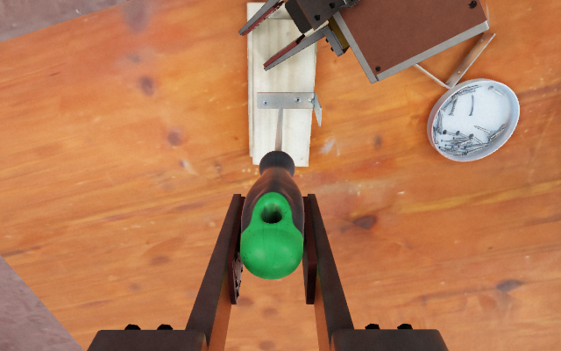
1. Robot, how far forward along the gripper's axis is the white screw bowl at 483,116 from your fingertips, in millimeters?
227 millimeters or so.
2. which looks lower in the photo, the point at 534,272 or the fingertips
The point at 534,272 is lower in the photo.
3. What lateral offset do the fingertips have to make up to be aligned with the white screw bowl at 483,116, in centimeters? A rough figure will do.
Roughly 24 centimeters to the right.
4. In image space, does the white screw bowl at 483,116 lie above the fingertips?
Yes.
